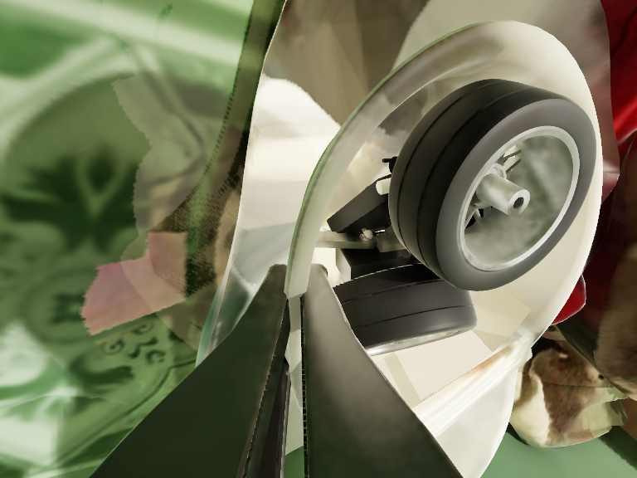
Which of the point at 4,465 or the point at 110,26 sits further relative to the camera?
the point at 4,465

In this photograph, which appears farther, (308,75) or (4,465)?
(4,465)

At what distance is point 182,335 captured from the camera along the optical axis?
0.234m

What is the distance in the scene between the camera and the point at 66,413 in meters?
0.224

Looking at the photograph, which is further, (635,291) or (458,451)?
(635,291)

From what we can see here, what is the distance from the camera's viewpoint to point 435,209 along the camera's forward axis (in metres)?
0.098

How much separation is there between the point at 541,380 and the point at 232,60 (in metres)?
0.378

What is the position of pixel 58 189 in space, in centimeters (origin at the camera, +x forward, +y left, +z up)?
(16.2, 8.9, 1.7)

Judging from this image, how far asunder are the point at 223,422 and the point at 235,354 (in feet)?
0.051

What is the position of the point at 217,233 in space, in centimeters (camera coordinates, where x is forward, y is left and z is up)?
(20.8, 4.4, 0.2)

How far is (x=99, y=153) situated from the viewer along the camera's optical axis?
16.1cm

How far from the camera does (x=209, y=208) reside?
198mm

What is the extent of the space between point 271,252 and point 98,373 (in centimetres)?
9.8

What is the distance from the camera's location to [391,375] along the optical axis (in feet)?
0.544

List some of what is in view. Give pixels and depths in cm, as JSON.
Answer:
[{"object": "wheel", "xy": [444, 147], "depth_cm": 9.8}]

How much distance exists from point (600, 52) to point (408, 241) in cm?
9.9

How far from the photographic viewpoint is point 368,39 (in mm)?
188

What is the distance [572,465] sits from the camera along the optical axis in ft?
1.340
